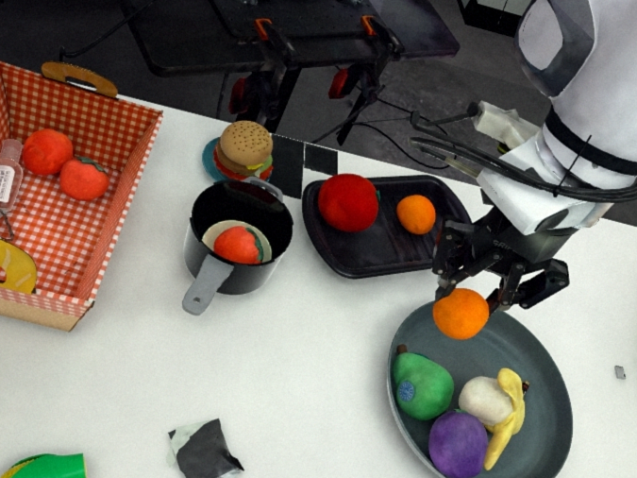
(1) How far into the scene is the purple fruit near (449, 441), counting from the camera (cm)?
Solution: roughly 67.8 cm
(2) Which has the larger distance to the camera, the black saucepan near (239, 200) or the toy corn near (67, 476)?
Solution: the black saucepan
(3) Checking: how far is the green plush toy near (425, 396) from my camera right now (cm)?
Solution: roughly 73.1 cm
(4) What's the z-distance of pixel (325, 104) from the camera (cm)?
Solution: roughly 219.4 cm
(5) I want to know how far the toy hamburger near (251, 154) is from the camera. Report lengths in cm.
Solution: roughly 83.6 cm
